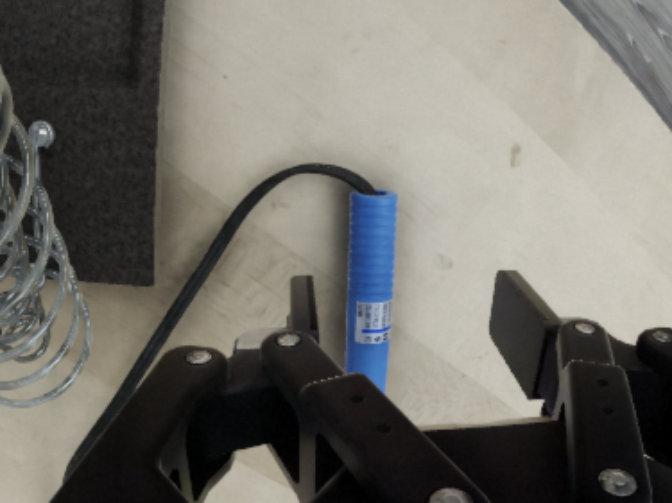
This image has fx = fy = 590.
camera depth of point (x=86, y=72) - 0.175 m
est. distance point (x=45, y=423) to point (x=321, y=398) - 0.192 m
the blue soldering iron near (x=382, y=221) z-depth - 0.198 m
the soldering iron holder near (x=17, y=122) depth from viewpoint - 0.111 m
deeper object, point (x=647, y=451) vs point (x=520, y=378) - Point (x=520, y=378)
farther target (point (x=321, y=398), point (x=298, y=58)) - Point (x=298, y=58)
